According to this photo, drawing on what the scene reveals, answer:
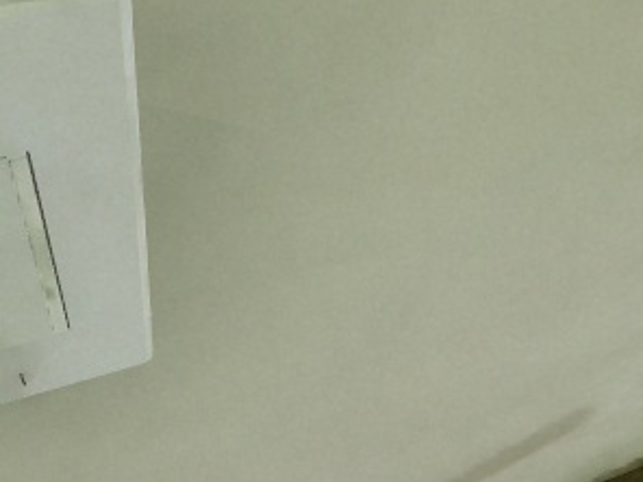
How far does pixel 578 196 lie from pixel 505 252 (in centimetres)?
3.1

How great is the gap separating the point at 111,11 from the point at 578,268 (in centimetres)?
24.1

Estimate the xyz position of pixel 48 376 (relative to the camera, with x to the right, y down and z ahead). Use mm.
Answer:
(-80, 40, 162)

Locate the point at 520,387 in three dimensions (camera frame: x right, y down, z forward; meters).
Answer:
(0.106, 0.083, 0.380)

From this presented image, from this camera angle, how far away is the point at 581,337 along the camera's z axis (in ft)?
1.175

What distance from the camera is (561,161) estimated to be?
0.215 m

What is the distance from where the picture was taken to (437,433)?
38.1cm

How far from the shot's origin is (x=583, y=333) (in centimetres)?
35.4

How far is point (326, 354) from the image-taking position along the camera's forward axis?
0.242 meters

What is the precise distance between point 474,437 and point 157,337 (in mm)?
296

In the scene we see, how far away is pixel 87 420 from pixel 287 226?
10.1 cm

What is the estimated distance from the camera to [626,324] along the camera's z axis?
0.374 meters

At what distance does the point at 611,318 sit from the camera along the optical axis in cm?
35.5

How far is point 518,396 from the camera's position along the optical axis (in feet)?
1.285

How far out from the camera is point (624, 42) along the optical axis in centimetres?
18.3

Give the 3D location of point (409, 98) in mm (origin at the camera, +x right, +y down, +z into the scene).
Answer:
(20, -36, 158)

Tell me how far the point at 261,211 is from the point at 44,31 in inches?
3.15
